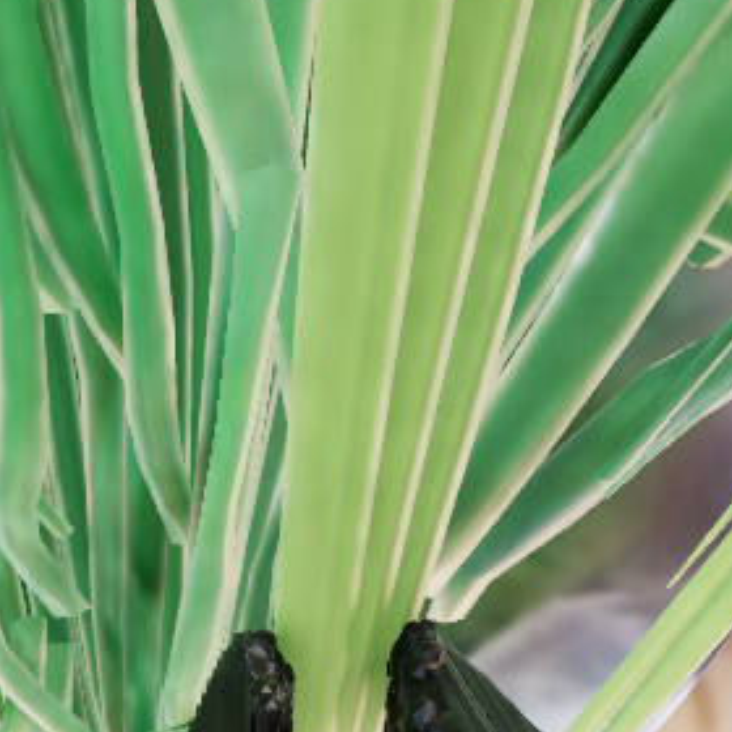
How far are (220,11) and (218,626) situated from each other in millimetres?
91

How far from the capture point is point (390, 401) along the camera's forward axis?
0.230 ft

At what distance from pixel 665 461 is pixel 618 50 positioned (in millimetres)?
175

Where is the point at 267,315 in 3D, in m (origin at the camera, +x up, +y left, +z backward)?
(0.005, 0.010, -0.118)

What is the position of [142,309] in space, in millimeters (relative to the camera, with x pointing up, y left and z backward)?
(5, 21, -112)

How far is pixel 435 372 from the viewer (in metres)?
0.070

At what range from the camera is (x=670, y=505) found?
29.6 centimetres

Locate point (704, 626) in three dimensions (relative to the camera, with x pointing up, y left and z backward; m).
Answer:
(-0.030, -0.038, -0.145)

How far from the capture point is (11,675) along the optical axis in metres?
0.154

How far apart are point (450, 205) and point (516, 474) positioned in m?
0.088

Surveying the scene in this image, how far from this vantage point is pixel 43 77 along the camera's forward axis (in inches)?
3.75

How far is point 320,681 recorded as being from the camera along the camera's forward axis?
0.289 feet

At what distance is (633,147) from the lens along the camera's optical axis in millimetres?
137

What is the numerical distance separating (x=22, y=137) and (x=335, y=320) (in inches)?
1.90

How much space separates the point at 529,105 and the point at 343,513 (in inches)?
1.08

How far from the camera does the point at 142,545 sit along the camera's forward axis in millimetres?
167

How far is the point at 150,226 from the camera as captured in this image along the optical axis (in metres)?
0.104
